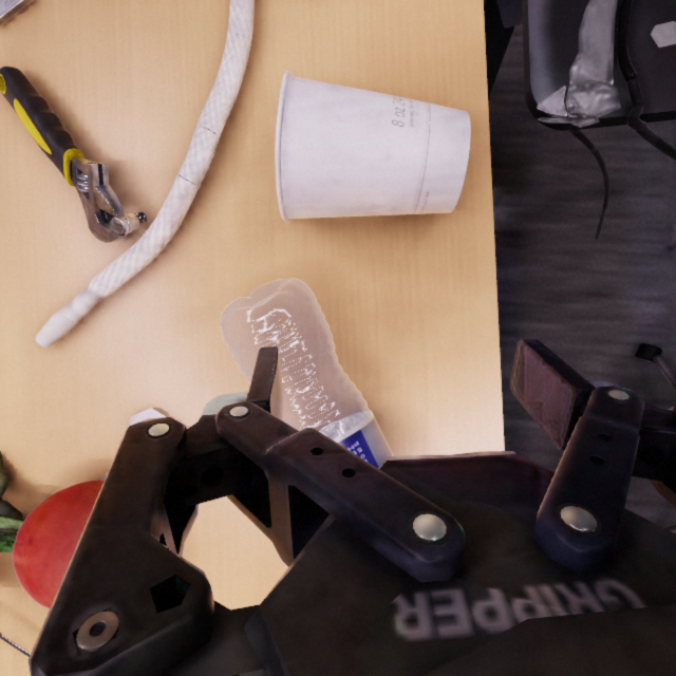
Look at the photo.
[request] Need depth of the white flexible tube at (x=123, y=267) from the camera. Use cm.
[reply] 32.8 centimetres
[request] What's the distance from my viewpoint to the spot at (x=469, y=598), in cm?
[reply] 6.7 centimetres
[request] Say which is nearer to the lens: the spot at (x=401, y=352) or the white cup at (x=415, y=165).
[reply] The white cup at (x=415, y=165)
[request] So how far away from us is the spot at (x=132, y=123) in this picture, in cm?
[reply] 34.2 centimetres
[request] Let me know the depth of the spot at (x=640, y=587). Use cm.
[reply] 6.9 centimetres
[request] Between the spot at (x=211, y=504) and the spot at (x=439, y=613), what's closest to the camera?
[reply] The spot at (x=439, y=613)
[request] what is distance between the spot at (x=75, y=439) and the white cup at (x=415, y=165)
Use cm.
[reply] 33.2 centimetres
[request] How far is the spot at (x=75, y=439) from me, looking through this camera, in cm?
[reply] 35.6 centimetres
